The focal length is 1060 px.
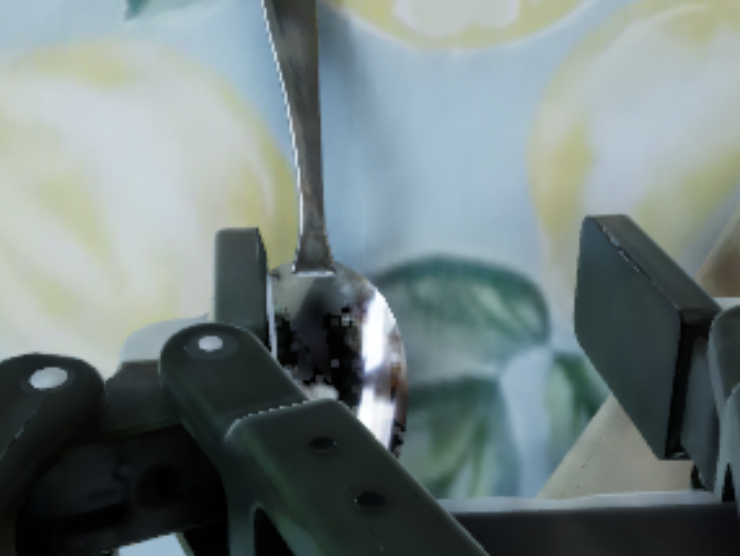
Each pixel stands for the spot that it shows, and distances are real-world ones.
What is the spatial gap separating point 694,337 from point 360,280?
6.8cm

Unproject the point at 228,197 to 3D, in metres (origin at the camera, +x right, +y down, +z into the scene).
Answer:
(-0.027, -0.015, 0.201)

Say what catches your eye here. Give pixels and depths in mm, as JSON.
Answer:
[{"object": "metal spoon", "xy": [342, 334], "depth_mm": 195}]

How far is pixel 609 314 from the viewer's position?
6.36 inches

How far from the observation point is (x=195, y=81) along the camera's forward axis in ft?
0.671

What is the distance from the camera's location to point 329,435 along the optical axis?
9.8 centimetres

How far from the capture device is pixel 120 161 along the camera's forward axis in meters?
0.200

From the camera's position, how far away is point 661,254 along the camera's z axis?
15.4 centimetres

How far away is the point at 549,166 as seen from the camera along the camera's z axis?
211 mm

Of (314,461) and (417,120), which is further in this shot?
(417,120)

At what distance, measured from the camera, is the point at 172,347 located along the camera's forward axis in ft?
0.395

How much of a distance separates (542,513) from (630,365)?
0.059 m

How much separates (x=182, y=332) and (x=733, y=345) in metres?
0.062

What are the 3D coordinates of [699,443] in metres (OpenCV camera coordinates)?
(0.040, 0.020, 0.138)

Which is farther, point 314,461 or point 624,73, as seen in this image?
point 624,73

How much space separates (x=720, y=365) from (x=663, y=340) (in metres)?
0.020

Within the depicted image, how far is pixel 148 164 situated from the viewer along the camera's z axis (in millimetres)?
200
